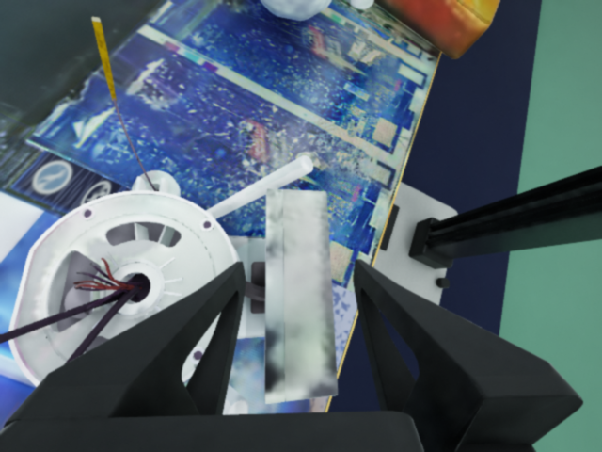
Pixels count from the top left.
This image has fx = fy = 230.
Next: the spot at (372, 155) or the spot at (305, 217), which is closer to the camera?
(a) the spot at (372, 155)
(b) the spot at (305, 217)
(b)
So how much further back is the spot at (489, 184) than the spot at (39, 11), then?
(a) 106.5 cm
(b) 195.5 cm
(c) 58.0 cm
(a)
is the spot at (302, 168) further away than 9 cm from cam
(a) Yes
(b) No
(a)
